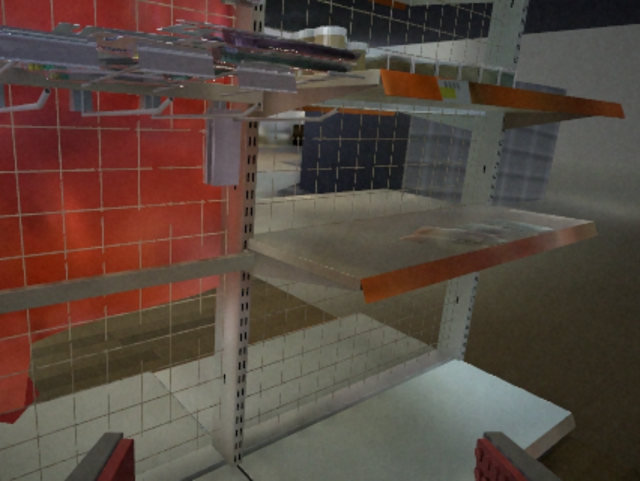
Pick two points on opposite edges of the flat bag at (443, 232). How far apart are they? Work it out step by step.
Actual size ~ 12.9 cm
Edges: (417, 229), (483, 238)
Apparent size = sqrt((483 - 417)**2 + (238 - 229)**2) = 67 px
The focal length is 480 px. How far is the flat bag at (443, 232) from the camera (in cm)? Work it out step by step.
Depth = focal length * actual size / apparent size = 480 * 12.9 / 67 = 92.4 cm
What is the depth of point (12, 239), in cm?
74.4
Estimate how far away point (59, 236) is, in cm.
78.4
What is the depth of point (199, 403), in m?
1.266
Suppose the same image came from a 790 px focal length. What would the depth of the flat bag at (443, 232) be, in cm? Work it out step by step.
Depth = focal length * actual size / apparent size = 790 * 12.9 / 67 = 152.1 cm
